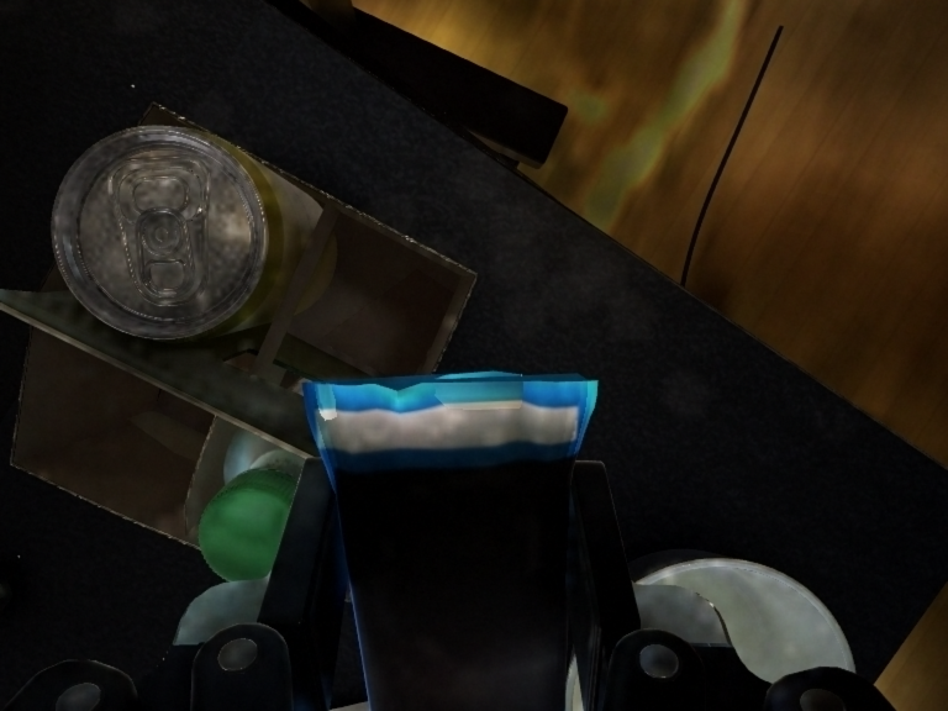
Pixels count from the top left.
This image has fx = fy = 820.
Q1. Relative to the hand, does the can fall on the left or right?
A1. left

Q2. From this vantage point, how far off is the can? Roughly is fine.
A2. 21 centimetres

